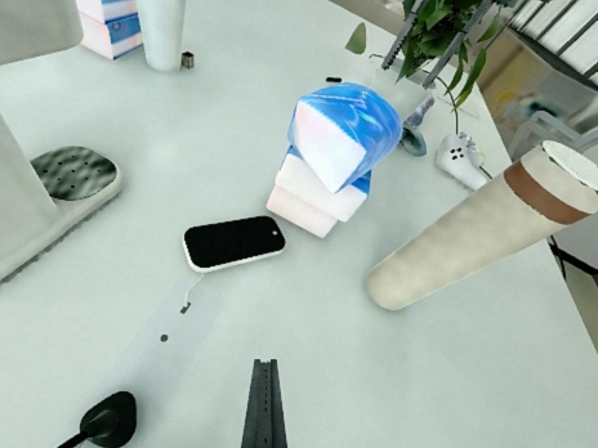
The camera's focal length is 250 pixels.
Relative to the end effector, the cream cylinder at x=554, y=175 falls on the right.
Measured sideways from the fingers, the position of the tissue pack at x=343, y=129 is three inches to the right.
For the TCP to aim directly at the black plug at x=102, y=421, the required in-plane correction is four inches to the left and two inches down.
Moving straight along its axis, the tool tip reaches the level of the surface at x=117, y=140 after ten inches.
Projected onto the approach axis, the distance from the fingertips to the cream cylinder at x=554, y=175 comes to two inches.
